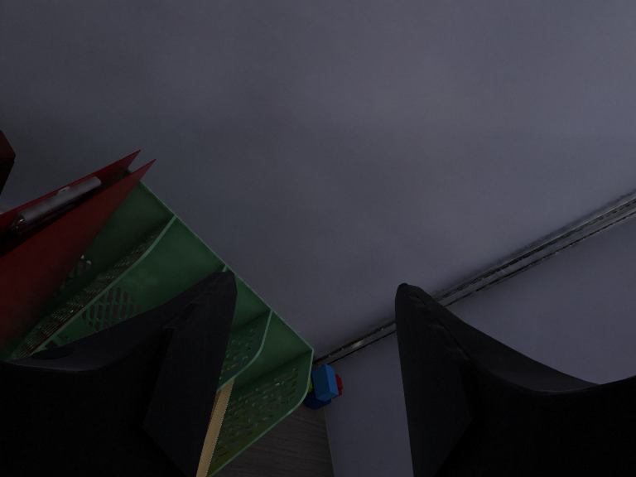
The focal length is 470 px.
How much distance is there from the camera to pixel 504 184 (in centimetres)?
80.8

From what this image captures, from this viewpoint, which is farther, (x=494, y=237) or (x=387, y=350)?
(x=387, y=350)

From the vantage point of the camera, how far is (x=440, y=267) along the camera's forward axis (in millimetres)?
967

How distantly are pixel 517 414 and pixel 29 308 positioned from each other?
561 millimetres

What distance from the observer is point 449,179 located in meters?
0.778

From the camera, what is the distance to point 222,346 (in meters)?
0.140

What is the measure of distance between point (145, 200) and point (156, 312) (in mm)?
437

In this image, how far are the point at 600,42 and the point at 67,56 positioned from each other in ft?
2.202

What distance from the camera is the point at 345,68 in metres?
0.601

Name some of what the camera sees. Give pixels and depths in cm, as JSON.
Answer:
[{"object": "thin red slab", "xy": [60, 220], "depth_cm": 34.8}]

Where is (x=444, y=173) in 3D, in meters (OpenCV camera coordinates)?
(0.205, -0.106, 0.767)

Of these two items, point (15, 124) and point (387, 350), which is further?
point (387, 350)

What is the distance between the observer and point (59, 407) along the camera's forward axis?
0.198 feet

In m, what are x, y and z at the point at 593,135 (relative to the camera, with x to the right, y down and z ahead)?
(0.440, -0.165, 0.753)

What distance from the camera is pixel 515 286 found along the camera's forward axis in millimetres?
956

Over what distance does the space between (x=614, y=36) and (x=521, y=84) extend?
4.92 inches

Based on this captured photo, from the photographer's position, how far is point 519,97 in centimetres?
67.6

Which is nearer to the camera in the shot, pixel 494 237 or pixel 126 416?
pixel 126 416
